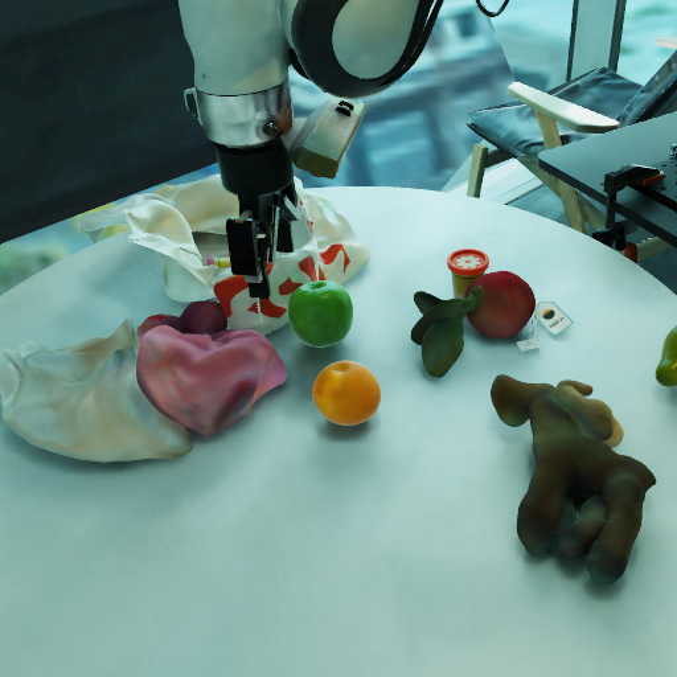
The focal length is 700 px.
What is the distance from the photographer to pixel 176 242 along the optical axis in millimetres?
912

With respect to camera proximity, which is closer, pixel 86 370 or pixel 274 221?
pixel 274 221

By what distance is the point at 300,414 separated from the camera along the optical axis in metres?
0.778

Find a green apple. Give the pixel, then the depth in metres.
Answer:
(319, 325), 0.812 metres

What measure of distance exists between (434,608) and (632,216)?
0.619m

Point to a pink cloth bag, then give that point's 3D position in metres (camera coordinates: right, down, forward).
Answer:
[199,364], at (-0.147, 0.027, 0.739)

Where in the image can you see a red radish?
(440, 339)

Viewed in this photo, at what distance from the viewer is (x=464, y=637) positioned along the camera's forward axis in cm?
56.1

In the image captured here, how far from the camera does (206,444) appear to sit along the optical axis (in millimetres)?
758

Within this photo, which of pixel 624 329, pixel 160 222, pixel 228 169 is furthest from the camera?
pixel 160 222

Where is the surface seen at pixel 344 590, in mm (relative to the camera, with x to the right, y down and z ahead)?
(5, 218, 605)

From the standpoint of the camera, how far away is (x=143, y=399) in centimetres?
74.6

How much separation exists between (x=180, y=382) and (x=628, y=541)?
44.1 cm

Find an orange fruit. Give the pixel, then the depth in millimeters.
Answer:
(335, 397), 714 millimeters

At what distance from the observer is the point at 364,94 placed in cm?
57.7

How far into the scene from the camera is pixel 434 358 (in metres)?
0.791

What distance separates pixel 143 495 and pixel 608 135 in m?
0.902

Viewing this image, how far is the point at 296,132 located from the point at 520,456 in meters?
0.386

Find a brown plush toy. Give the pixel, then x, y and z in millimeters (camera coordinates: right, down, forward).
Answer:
[574,442], at (213, 94, 631)

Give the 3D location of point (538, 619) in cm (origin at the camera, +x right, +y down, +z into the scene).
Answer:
(16.2, 22.7, 56.6)

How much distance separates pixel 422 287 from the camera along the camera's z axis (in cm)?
93.9

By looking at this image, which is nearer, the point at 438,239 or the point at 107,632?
the point at 107,632
